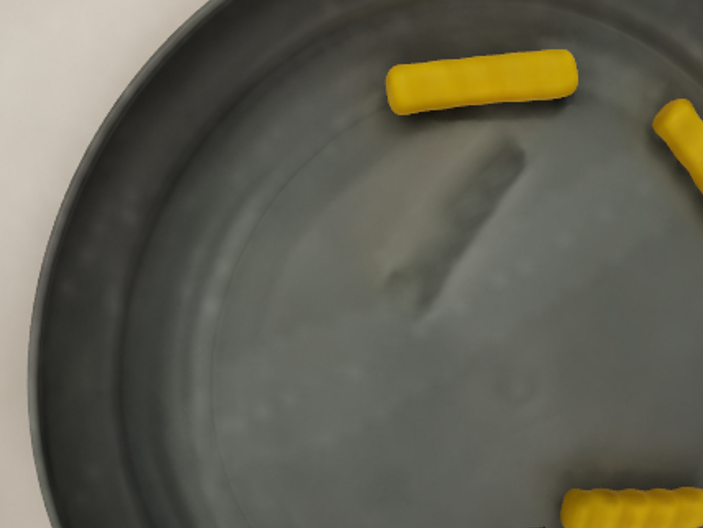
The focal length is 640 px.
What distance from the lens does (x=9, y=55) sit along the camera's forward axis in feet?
0.53

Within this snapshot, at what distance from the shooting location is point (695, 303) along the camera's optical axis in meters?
0.18

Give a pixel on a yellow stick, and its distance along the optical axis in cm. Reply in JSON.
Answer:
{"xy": [491, 83], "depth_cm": 15.8}

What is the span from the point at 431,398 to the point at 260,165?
7.8 centimetres

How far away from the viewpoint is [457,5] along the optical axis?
0.548ft

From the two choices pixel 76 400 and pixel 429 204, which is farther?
pixel 429 204

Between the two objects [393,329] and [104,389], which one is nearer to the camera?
[104,389]

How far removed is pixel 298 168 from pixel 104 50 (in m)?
0.07

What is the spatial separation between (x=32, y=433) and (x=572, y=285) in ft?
0.48

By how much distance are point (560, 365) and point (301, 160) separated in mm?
93

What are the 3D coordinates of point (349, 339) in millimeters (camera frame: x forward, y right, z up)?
(170, -1, -20)

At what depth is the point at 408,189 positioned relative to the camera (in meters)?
0.17

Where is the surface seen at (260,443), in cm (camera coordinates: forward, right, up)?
(16.8, -2.4, -4.9)

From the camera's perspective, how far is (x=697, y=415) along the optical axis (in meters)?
0.18

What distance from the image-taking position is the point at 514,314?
17.4cm

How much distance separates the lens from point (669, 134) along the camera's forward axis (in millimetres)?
168

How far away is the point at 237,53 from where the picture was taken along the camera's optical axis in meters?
0.15

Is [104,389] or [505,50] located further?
[505,50]
